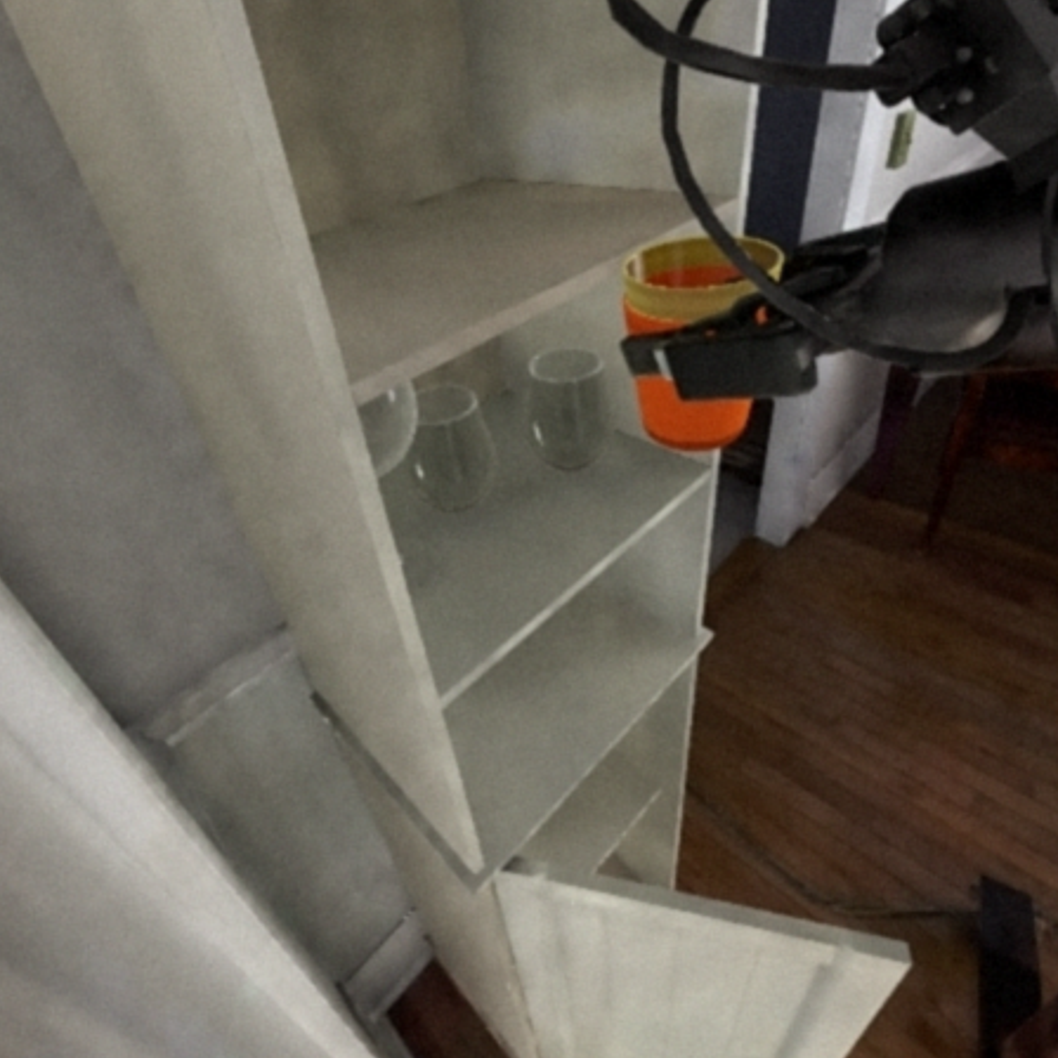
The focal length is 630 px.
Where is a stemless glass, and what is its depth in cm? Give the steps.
Pixel: (567, 412)
Opposite edges: (569, 347), (569, 472)
Size in the image = 472 - 347 = 125 px
True size ≈ 12.2 cm
Distance = focal length · true size / size in the image = 630 · 12.2 / 125 = 61.5 cm
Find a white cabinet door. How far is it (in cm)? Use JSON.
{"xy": [690, 981], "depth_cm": 64.3}
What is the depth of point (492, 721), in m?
0.695
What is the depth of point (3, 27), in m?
0.399
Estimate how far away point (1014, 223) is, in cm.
19.9
